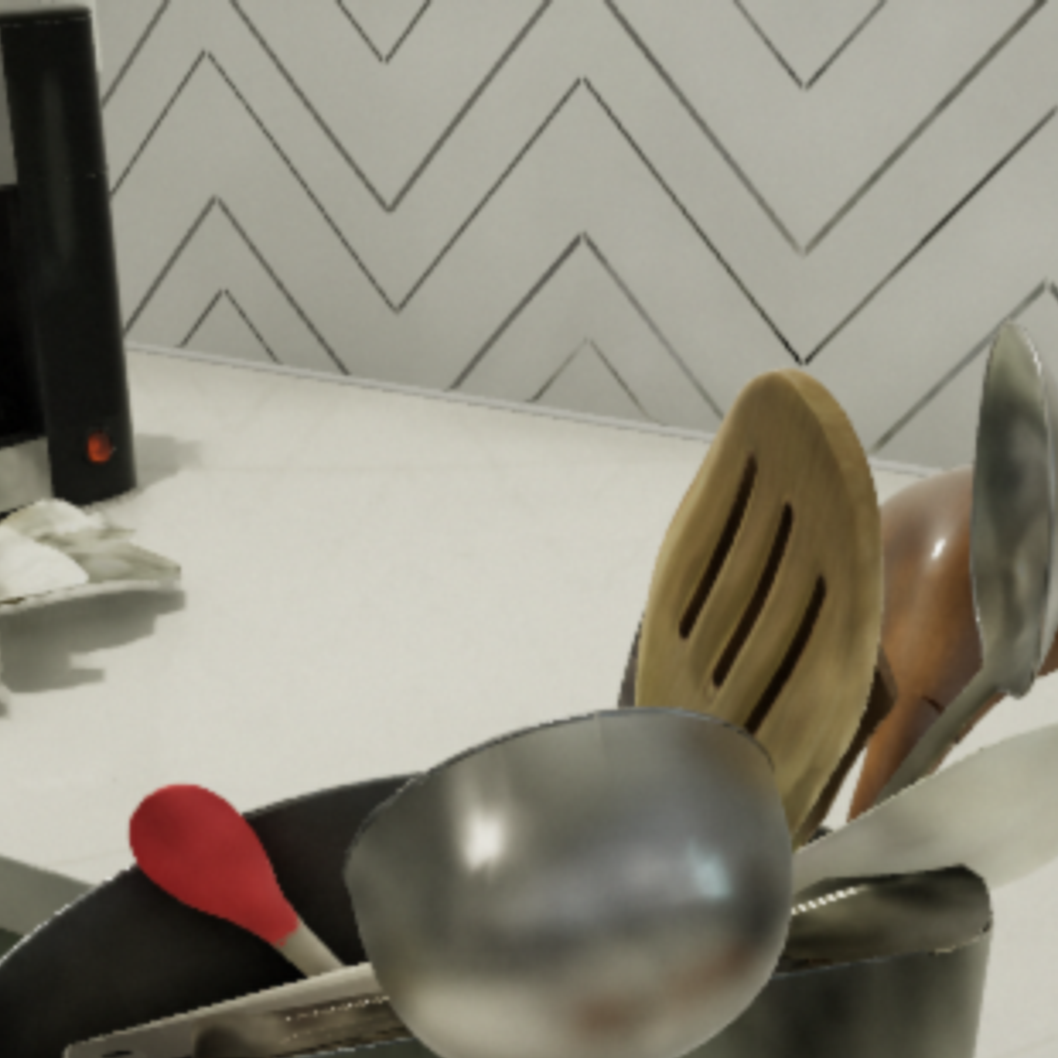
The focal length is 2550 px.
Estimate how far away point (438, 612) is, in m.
1.17
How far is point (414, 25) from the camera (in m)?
1.50
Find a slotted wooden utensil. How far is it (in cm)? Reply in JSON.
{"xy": [769, 496], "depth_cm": 38.6}
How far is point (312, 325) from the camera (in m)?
1.62
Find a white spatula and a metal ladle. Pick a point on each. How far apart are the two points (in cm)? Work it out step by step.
White spatula: pixel (1005, 803), depth ≈ 48.4 cm
Metal ladle: pixel (544, 868), depth ≈ 34.9 cm
Gap across the image ≈ 8.2 cm
Depth gap = 48.4 − 34.9 = 13.5 cm
Total distance = √(gap across the image² + depth gap²) = √(8.2² + 13.5²) = 15.8 cm
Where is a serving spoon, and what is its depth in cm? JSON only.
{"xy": [1028, 441], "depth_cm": 51.0}
